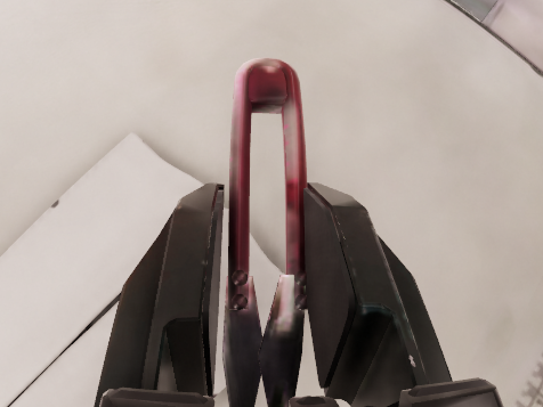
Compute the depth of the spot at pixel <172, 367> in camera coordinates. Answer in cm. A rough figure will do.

About 6 centimetres

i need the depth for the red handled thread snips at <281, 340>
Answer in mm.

About 93 millimetres

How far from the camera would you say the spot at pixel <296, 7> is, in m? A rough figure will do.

About 0.20 metres

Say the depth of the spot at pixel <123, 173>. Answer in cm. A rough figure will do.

About 16 centimetres

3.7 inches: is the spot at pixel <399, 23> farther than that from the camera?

Yes

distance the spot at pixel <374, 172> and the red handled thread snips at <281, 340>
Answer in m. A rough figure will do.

About 0.10 metres

